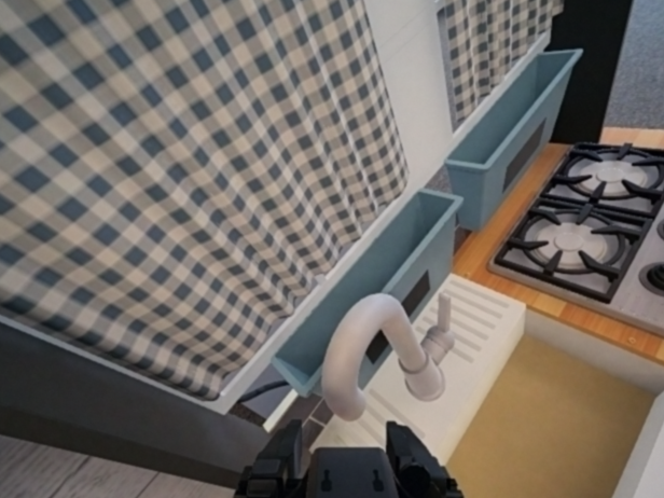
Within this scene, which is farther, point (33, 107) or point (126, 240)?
point (126, 240)

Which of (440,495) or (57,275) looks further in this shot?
(57,275)

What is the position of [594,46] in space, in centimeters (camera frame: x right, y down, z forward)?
(36.7, -28.3, 43.4)

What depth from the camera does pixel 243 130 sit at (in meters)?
0.186

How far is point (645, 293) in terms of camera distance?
34.9 centimetres

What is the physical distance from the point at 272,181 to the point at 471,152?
315 mm

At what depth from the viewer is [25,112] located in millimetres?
130

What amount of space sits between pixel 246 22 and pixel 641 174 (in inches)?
21.93

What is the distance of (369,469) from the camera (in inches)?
3.98

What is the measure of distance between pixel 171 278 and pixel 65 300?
5.0cm

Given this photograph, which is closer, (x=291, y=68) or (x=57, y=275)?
(x=57, y=275)

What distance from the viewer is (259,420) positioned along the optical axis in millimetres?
1014

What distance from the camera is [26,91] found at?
127 millimetres

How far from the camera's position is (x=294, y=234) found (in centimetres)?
24.2

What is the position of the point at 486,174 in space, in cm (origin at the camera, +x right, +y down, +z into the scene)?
(17.9, -8.7, 35.9)

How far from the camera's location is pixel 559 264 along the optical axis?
404 millimetres

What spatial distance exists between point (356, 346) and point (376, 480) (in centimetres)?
12.2
